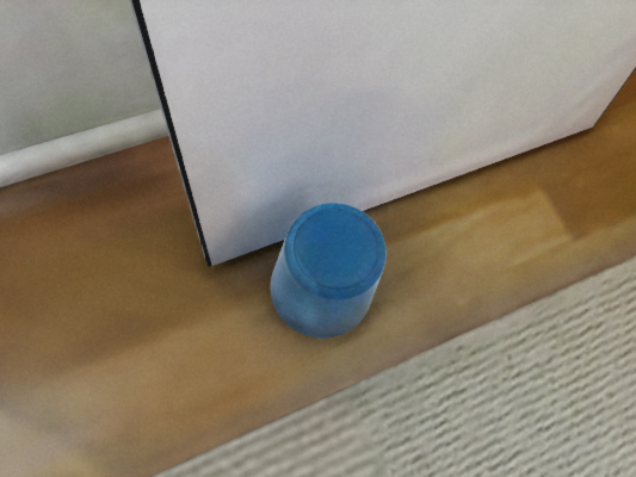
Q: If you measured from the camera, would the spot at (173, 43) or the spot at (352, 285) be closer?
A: the spot at (173, 43)
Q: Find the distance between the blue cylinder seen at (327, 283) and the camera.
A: around 32.3 centimeters
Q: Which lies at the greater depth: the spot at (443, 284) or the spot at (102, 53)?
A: the spot at (443, 284)
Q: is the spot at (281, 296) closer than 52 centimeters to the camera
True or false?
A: true
